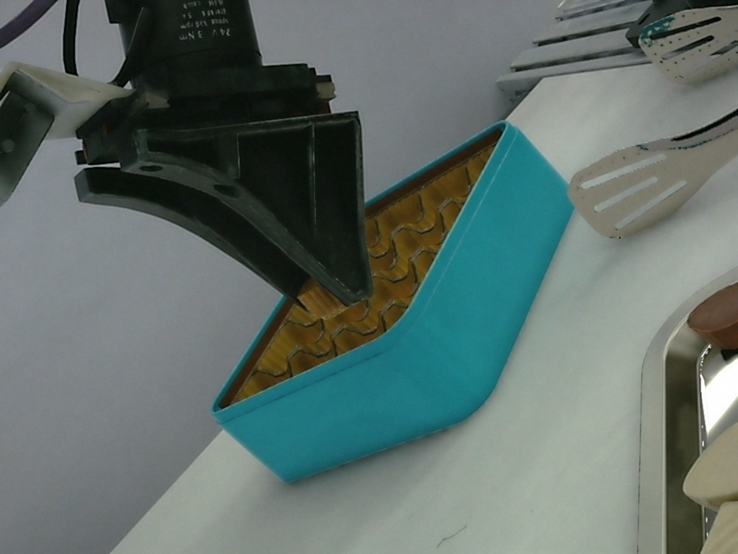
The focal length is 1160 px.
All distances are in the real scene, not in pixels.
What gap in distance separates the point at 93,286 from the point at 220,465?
20.1 centimetres

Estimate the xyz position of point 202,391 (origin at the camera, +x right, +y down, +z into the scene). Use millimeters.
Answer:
(-134, 92, 939)

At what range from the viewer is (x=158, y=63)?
18.68 inches

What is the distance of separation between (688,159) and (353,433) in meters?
0.222

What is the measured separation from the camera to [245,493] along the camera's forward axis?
72.0 cm

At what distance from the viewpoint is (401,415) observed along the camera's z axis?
58.8 cm

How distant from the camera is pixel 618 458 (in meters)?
0.453

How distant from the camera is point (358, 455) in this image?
629 mm

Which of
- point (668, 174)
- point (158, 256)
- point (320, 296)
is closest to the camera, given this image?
point (320, 296)

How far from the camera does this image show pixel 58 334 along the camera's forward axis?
2.954 ft

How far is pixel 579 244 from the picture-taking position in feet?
2.046

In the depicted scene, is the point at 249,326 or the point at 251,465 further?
the point at 249,326

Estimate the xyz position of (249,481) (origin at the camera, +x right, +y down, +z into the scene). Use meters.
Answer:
(-0.075, 0.128, 0.729)

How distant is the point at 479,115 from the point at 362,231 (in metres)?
0.514

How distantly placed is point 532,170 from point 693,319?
213 millimetres

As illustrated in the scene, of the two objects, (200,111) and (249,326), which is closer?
(200,111)

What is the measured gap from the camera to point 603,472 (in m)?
0.453
